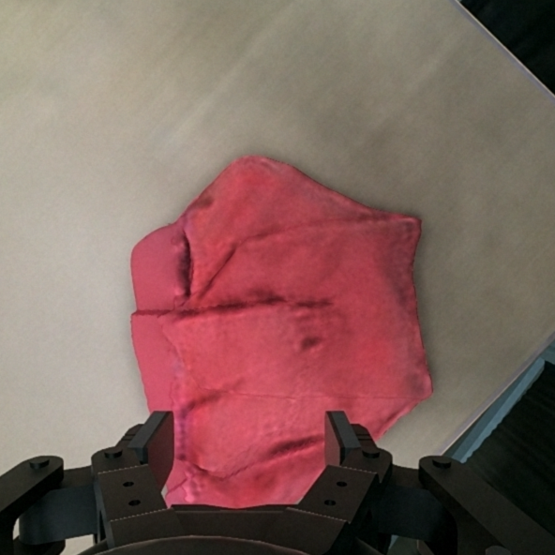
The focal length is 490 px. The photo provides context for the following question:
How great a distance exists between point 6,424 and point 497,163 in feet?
1.163

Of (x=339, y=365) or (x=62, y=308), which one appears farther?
(x=62, y=308)

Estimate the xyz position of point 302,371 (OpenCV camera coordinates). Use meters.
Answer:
(0.014, 0.053, 0.278)

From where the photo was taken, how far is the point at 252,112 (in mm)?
304

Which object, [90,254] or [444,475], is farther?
[90,254]

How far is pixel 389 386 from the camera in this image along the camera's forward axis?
11.50 inches

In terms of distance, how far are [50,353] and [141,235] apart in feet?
0.316

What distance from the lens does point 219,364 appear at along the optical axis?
0.916ft

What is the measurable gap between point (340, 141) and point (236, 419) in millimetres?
180

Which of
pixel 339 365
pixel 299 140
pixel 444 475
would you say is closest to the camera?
pixel 444 475

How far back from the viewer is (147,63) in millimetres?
302

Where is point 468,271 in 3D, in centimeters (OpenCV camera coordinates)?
(12.1, -0.4, 31.2)

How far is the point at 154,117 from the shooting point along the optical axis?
0.304 m

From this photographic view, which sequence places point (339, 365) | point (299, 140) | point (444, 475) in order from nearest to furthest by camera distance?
point (444, 475) < point (339, 365) < point (299, 140)

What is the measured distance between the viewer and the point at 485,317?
1.029 ft

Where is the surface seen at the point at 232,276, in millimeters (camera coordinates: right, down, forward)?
(-26, -1, 287)

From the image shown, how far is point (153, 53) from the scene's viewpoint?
30.1 centimetres

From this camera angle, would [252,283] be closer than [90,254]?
Yes

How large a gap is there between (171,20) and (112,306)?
182mm

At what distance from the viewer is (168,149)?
0.305 metres

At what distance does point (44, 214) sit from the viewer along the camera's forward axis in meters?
0.307

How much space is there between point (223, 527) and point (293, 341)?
0.174 m

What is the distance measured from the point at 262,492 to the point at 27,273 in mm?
199
